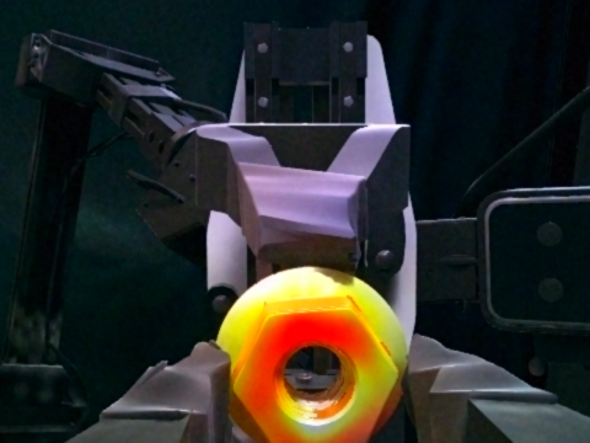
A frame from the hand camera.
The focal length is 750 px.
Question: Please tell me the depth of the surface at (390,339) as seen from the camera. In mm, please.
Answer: Around 132 millimetres

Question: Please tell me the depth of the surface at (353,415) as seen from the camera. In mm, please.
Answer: Around 123 millimetres

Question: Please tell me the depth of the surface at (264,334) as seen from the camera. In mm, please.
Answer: Around 121 millimetres

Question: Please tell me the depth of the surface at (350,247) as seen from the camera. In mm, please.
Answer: Around 128 millimetres

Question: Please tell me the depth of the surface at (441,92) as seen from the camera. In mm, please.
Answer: Around 722 millimetres

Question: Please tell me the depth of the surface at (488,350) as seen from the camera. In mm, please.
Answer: Around 717 millimetres

